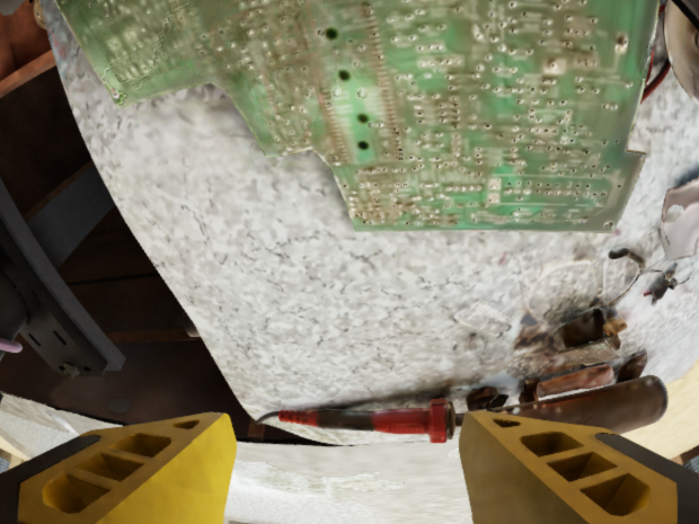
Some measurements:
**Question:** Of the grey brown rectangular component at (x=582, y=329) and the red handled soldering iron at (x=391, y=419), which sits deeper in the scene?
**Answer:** red handled soldering iron

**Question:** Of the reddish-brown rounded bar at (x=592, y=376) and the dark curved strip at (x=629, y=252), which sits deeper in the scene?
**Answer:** reddish-brown rounded bar

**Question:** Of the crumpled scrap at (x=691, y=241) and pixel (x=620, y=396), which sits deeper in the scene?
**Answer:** pixel (x=620, y=396)

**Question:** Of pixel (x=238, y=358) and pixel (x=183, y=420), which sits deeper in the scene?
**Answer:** pixel (x=238, y=358)

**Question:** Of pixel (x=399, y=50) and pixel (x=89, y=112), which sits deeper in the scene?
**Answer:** pixel (x=89, y=112)

